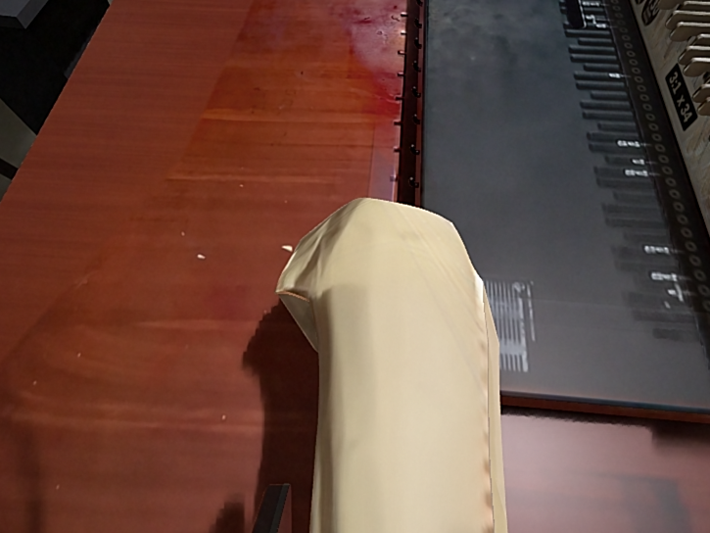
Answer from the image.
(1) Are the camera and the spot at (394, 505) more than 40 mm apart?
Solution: Yep
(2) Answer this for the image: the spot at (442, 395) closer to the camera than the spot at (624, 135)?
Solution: Yep
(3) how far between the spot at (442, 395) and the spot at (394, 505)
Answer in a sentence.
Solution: It comes to 29 mm.
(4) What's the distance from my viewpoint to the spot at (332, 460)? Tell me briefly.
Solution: Roughly 117 mm.
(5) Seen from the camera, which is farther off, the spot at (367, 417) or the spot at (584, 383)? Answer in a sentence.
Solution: That's the spot at (584, 383).
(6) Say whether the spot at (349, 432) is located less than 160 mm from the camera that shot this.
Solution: Yep
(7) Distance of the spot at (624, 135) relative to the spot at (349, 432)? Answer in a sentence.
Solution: It comes to 251 mm.
